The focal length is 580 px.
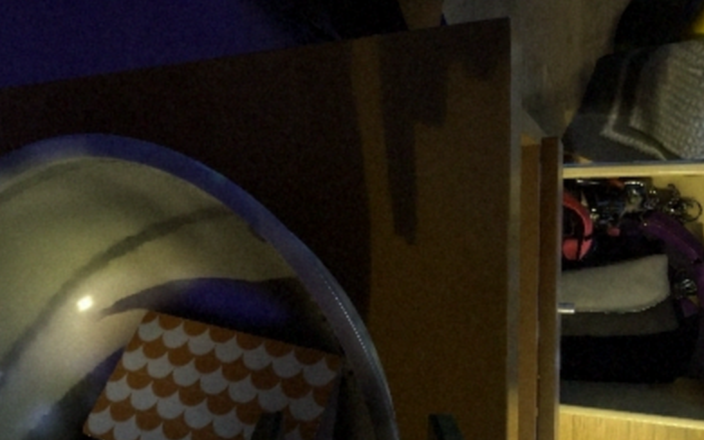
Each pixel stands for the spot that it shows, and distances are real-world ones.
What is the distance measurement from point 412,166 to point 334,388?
0.278 feet

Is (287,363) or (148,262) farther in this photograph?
(148,262)

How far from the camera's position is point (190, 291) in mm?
239

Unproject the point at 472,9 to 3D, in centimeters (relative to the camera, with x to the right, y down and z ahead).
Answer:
(32.7, -57.1, 164.2)

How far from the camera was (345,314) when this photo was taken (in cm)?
13.4

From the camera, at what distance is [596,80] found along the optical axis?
1493 millimetres

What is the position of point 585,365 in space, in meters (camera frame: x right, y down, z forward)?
(0.316, 0.198, 0.778)

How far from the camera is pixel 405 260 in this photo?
8.16 inches

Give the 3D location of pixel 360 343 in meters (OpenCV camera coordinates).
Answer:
(0.002, 0.029, 0.133)

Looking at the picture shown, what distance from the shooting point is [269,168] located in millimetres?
226

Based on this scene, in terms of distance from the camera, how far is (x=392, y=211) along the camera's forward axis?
0.683 ft

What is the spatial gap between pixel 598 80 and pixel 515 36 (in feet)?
4.703

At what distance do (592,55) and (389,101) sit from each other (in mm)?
1508

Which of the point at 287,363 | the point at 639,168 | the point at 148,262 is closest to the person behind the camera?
the point at 287,363

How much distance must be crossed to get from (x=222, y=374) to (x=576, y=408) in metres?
0.604

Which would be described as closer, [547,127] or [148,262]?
[148,262]

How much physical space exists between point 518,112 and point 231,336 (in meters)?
0.137

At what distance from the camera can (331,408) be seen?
207 mm

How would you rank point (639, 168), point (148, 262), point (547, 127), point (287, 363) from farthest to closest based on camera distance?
point (547, 127) → point (639, 168) → point (148, 262) → point (287, 363)

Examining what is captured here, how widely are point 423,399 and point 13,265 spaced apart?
0.161 metres

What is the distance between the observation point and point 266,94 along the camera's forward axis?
224 millimetres

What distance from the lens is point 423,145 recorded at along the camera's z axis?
0.203 metres
